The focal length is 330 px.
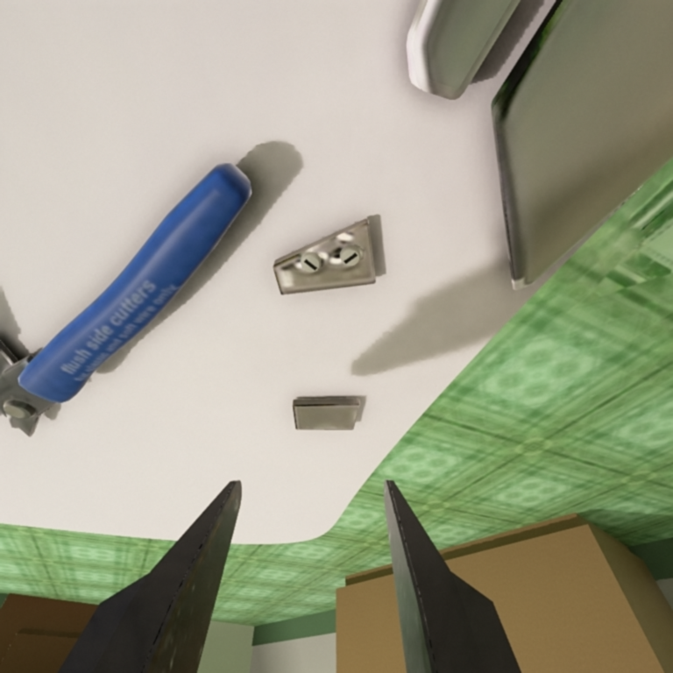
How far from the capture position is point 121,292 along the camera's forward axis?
7.3cm

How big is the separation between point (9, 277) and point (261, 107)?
3.05 inches

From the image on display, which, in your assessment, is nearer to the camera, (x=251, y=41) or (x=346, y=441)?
(x=251, y=41)

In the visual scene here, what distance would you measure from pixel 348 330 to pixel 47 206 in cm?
7.5

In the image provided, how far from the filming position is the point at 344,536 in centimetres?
98.7

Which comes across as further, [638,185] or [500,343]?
[500,343]

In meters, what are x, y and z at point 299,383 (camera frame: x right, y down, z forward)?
(-0.012, 0.016, 0.112)

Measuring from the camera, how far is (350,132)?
63 millimetres

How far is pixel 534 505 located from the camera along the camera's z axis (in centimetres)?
83.6

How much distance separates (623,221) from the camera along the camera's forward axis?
348 millimetres

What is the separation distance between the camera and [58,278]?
0.08m

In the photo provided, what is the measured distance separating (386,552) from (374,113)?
4.192ft

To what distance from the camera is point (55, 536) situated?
982 mm

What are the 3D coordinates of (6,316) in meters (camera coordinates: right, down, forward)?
(-0.091, -0.005, 0.093)

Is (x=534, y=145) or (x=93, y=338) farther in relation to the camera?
(x=93, y=338)

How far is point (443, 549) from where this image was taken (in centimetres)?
106.3

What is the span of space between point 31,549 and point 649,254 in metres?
1.66
